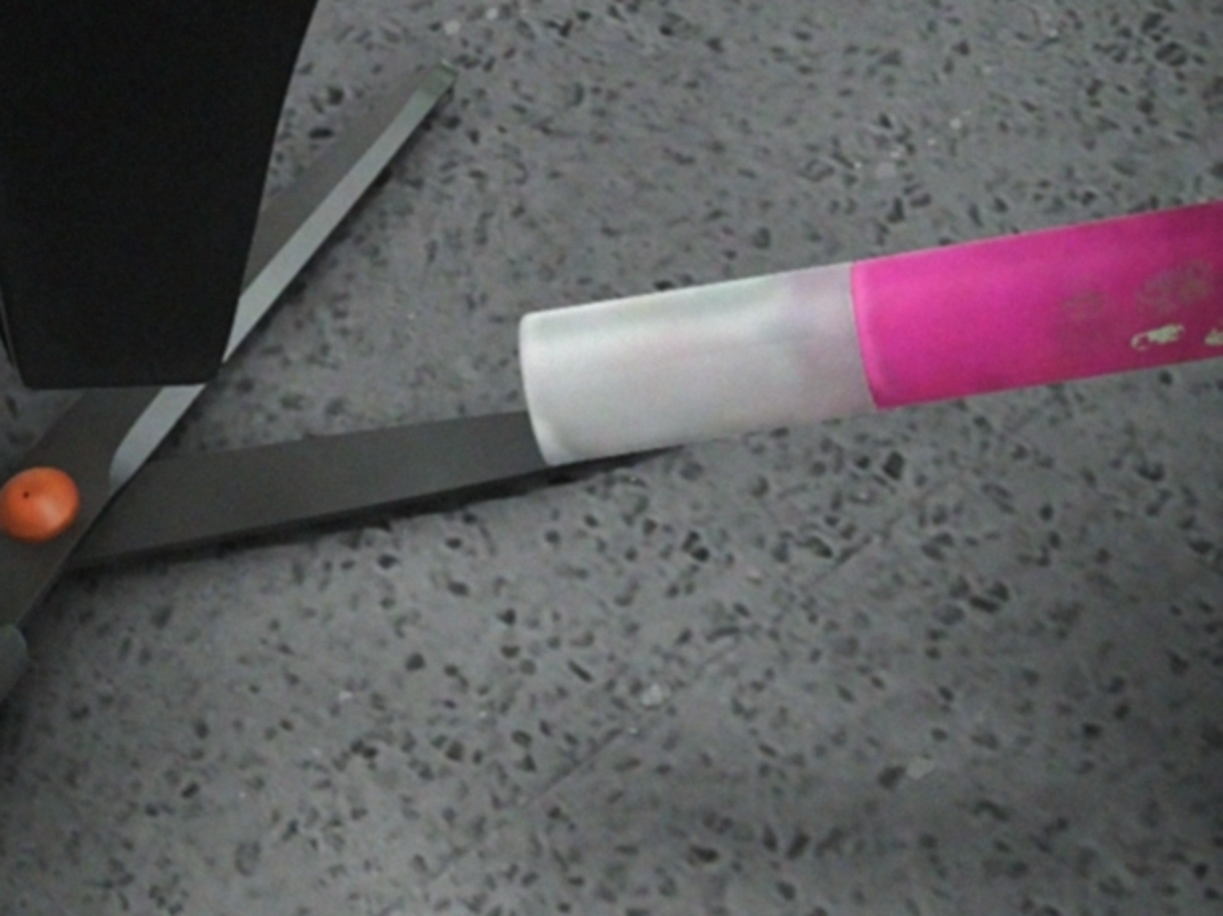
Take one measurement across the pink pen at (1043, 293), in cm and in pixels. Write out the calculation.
True span ≈ 1.5 cm
Opposite edges: (1033, 231), (1058, 381)
Span in pixels = √((1058 - 1033)² + (381 - 231)²) = 152 px
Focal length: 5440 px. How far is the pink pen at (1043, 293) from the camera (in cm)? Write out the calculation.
Depth = focal length · true span / span in pixels = 5440 · 1.5 / 152 = 53.7 cm
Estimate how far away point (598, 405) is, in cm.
53.6
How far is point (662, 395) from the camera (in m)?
0.54
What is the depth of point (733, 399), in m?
0.53
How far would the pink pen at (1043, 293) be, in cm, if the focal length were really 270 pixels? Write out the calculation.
Depth = focal length · true span / span in pixels = 270 · 1.5 / 152 = 2.7 cm
